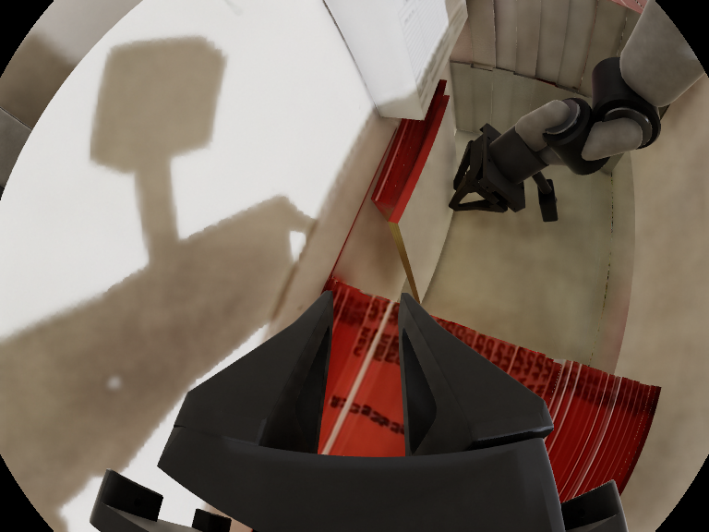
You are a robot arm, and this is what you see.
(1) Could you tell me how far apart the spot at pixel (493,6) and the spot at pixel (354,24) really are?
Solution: 26.5 cm
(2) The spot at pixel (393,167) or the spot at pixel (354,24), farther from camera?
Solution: the spot at pixel (393,167)
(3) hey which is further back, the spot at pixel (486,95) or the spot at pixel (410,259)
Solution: the spot at pixel (486,95)
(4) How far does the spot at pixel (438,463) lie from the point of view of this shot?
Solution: 3.4 cm
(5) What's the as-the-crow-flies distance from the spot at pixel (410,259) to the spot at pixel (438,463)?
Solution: 22.1 cm
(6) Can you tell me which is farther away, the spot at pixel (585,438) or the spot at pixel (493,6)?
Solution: the spot at pixel (493,6)
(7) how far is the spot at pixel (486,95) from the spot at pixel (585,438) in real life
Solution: 46.7 cm
